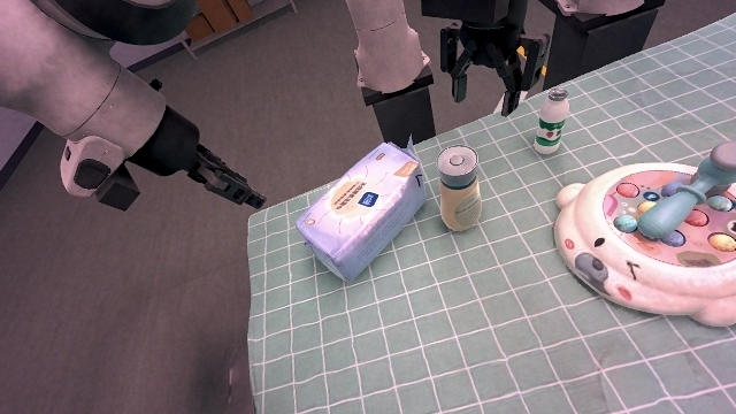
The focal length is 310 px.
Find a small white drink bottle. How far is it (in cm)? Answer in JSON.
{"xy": [549, 109], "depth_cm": 46.4}
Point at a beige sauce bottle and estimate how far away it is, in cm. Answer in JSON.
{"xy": [467, 200], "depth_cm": 43.5}
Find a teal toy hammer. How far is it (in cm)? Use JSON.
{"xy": [669, 216], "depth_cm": 34.6}
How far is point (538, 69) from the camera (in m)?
0.378
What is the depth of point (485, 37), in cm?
38.3
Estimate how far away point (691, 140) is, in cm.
47.1
